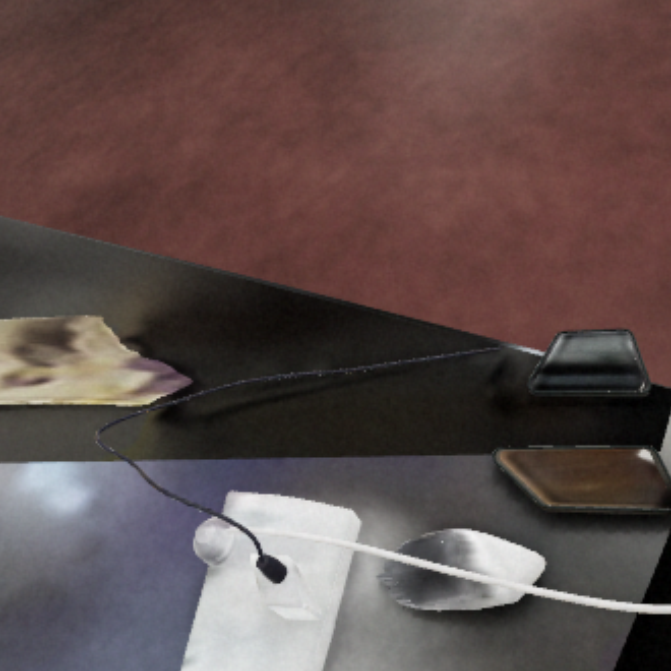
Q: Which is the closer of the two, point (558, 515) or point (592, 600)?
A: Point (592, 600).
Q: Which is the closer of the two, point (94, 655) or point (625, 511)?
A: Point (625, 511).
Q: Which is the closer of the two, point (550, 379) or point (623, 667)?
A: Point (623, 667).
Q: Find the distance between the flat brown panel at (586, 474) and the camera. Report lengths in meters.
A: 0.520 m.
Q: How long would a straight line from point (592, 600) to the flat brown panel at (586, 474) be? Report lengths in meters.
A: 0.106 m.
